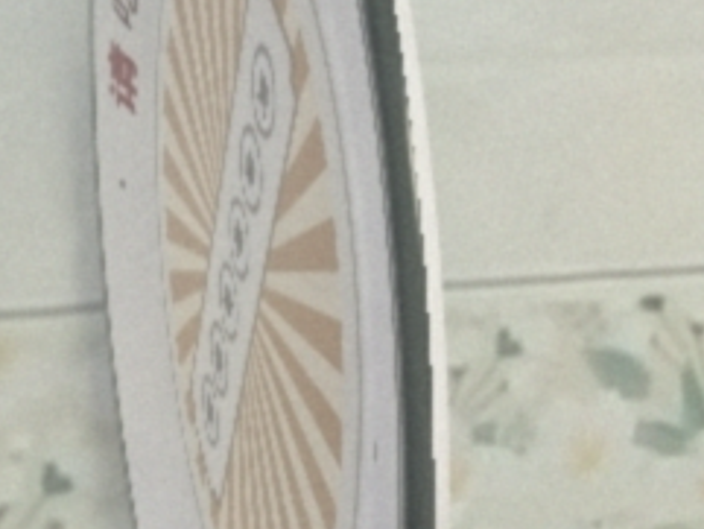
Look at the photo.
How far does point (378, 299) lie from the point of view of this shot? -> 12.4 centimetres.
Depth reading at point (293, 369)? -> 17.4 centimetres.
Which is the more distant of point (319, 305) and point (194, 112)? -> Point (194, 112).
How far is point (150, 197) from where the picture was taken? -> 25.7 centimetres.
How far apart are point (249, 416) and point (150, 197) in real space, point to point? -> 7.1 centimetres.
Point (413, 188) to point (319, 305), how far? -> 4.9 centimetres.
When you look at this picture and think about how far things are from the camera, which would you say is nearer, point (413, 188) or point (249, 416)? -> Point (413, 188).
